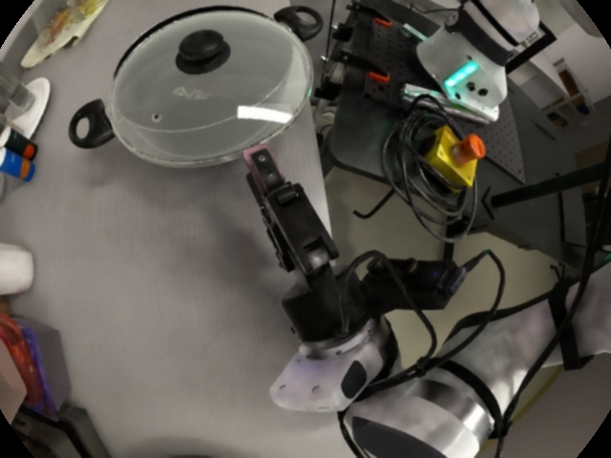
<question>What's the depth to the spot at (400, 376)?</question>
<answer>145 mm</answer>
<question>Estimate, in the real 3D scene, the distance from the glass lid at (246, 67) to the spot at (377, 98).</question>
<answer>235 mm</answer>
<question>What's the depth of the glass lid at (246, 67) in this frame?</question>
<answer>207 mm</answer>
